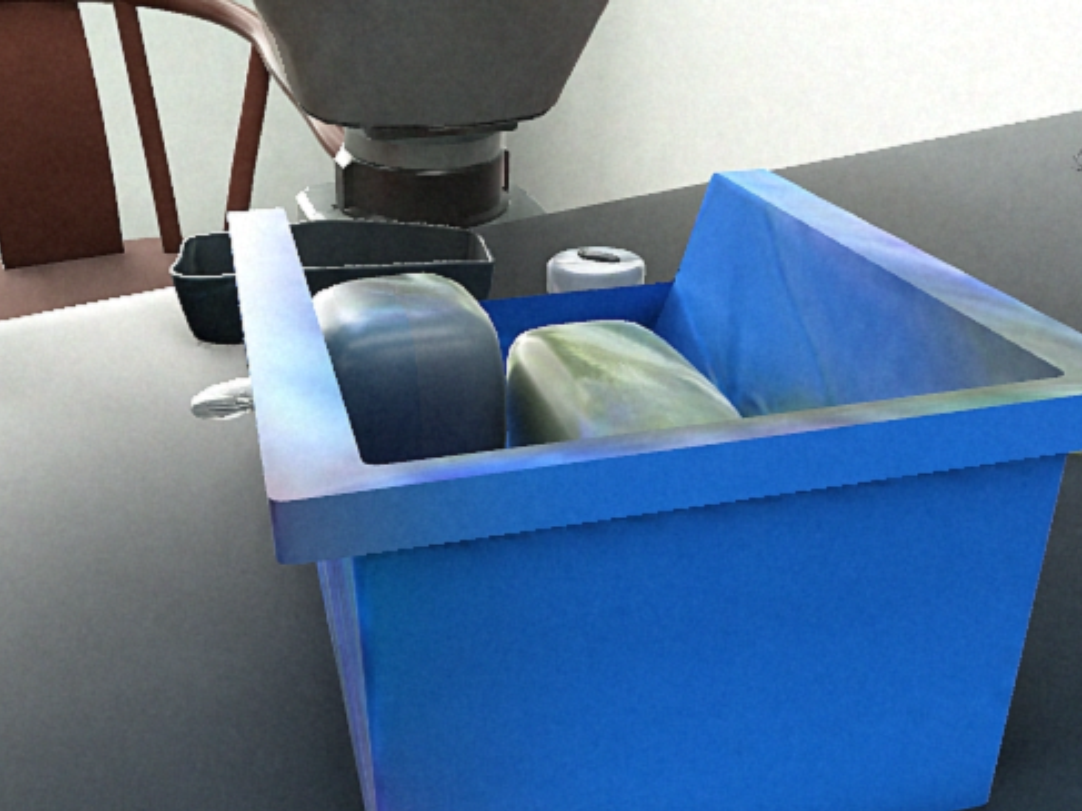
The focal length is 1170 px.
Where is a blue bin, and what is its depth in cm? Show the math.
Pixel: (916, 398)
Endpoints: (318, 570), (1066, 460)
Apparent size = sqrt((1066 - 318)**2 + (570 - 460)**2) = 756 px
True size ~ 11.3 cm
Depth = focal length * true size / apparent size = 1170 * 11.3 / 756 = 17.5 cm
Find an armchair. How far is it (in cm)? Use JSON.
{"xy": [34, 123], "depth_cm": 141.3}
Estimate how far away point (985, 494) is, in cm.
17.3
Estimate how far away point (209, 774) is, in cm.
21.7
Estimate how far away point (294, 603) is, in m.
0.266
